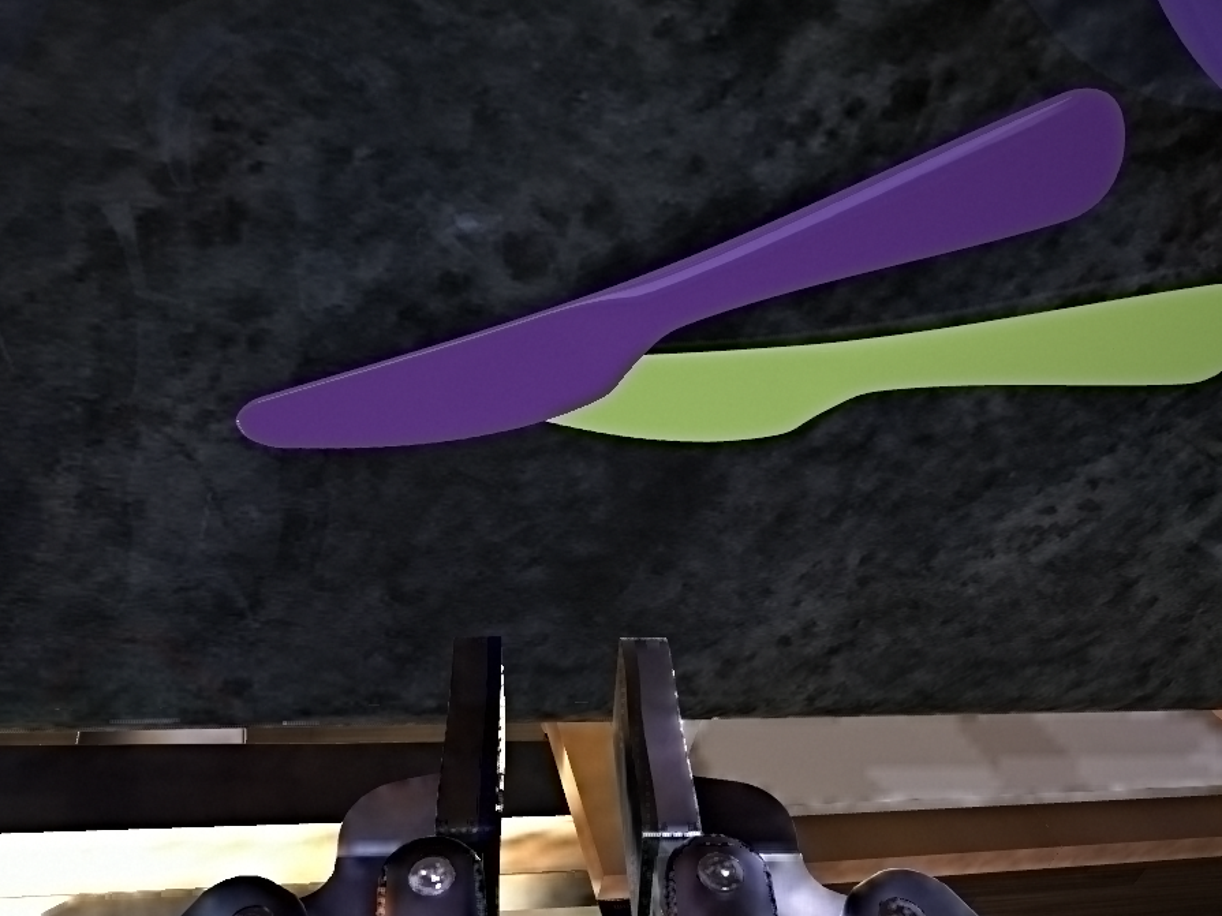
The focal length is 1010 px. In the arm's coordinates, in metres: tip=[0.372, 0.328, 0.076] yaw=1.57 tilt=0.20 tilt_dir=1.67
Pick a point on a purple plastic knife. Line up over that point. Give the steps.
Purple plastic knife: pixel (1004, 194)
Going straight down, the gripper lands at: (481, 449)
Gap right in the image ≈ 0.098 m
Gap up in the image ≈ 0.049 m
Image right, in the arm's axes = (cos(yaw), sin(yaw)) = (cos(1.57), sin(1.57)) = (0.001, 1.000)
Image up, in the arm's axes = (-sin(yaw), cos(yaw)) = (-1.000, 0.001)
Move = gap right × image right + gap up × image up = 0.098 × (0.001, 1.000) + 0.049 × (-1.000, 0.001) = (-0.049, 0.098) m
New position = tip + move = (0.372, 0.328) + (-0.049, 0.098) = (0.323, 0.426) m
Distance to move = √((-0.049)² + 0.098²) = 0.110 m
Lined up already (within 0.02 m)? 0.110 ≥ 0.02, so no
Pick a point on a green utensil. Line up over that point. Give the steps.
Green utensil: pixel (1129, 337)
Going straight down, the gripper lands at: (481, 449)
Gap right in the image ≈ 0.140 m
Gap up in the image ≈ 0.016 m
Image right, in the arm's axes = (cos(yaw), sin(yaw)) = (cos(1.57), sin(1.57)) = (0.001, 1.000)
Image up, in the arm's axes = (-sin(yaw), cos(yaw)) = (-1.000, 0.001)
Move = gap right × image right + gap up × image up = 0.140 × (0.001, 1.000) + 0.016 × (-1.000, 0.001) = (-0.016, 0.140) m
New position = tip + move = (0.372, 0.328) + (-0.016, 0.140) = (0.356, 0.468) m
Distance to move = √((-0.016)² + 0.140²) = 0.141 m
Lined up already (within 0.02 m)? 0.141 ≥ 0.02, so no
